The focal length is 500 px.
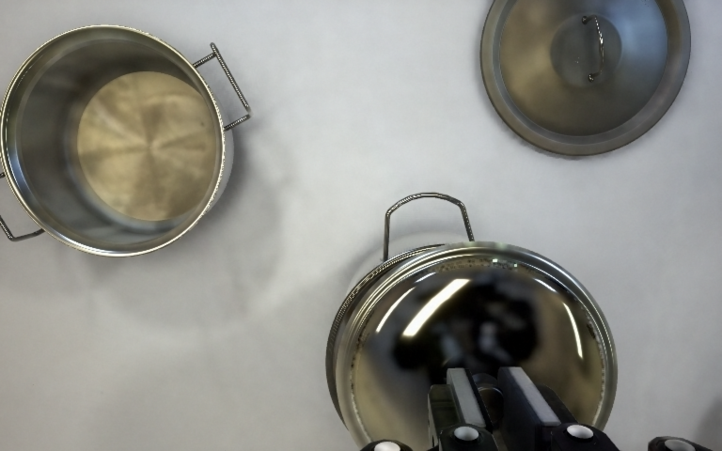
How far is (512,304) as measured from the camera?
156 mm

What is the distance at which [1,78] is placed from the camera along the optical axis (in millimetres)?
254

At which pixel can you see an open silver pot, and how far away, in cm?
[133,149], 25.6 cm

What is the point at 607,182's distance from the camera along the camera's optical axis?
25.2cm

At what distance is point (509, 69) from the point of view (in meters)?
0.246

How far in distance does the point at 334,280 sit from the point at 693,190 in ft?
0.615

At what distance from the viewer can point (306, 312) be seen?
0.868 feet

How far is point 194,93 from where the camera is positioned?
0.251 meters

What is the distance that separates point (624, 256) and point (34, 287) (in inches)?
12.22

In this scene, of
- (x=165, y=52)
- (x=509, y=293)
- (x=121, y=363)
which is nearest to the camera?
(x=509, y=293)

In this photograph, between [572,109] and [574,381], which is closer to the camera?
[574,381]

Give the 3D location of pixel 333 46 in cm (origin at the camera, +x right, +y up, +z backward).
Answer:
(-1.4, 8.9, -24.8)

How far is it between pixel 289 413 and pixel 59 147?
0.598 ft

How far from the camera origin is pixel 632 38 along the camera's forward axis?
24.1cm

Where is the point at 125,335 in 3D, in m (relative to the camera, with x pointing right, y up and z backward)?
(-0.127, -0.059, -0.269)

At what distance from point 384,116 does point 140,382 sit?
19.4cm

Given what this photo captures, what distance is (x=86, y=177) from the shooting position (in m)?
0.258
